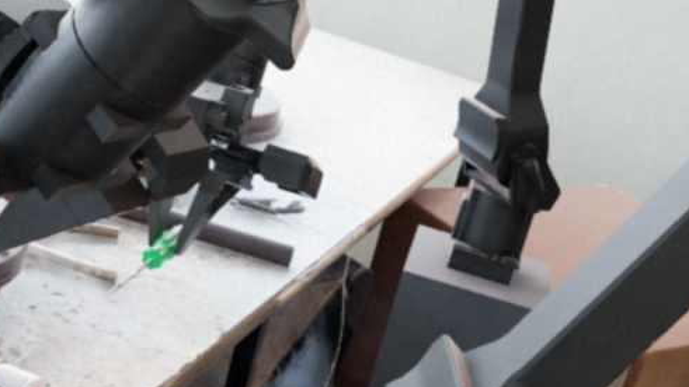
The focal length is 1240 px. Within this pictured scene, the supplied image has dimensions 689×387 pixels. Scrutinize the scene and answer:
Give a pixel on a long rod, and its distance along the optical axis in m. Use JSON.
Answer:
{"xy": [233, 236], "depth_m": 1.049}

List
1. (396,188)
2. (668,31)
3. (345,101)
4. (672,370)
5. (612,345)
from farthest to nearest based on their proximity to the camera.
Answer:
(668,31), (345,101), (396,188), (672,370), (612,345)

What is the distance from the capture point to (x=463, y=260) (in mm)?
1162

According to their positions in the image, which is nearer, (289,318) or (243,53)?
(243,53)

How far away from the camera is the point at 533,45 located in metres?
1.086

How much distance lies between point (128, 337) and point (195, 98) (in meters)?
0.173

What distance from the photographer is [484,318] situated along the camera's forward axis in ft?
3.711

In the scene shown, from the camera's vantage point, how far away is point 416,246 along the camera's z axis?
120.0 centimetres

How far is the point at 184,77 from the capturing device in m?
0.482

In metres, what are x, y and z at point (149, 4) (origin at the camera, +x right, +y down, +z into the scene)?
(-0.072, -0.069, 0.461)

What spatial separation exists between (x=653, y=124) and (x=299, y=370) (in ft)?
3.779

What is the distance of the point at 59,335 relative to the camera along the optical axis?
0.846 m

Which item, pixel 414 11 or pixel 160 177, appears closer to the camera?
pixel 160 177

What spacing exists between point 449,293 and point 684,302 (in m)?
0.613

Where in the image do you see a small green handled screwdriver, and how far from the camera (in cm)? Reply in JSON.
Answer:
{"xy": [153, 257], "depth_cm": 92.7}

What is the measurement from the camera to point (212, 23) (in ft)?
1.516

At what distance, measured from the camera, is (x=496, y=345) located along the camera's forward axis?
22.04 inches

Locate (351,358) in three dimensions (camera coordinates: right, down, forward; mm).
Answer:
(9, 202, 1514)

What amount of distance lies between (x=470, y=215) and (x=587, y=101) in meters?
1.185
